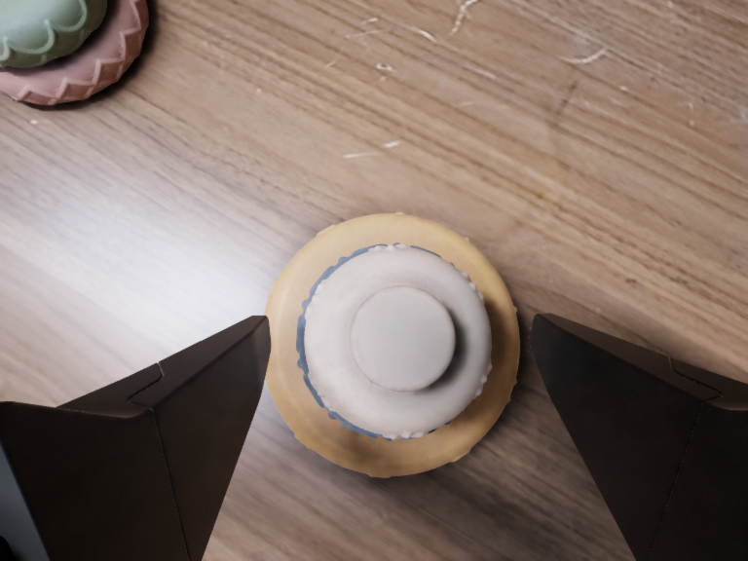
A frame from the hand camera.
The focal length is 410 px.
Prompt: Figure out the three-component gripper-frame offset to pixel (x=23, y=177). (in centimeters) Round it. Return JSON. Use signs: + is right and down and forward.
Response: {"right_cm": -15, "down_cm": -3, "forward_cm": 7}

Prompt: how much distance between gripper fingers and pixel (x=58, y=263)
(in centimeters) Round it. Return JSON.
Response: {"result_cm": 14}

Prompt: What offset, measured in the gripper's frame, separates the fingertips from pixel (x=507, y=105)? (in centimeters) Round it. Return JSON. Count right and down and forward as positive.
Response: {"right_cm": 5, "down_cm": -6, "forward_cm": 9}

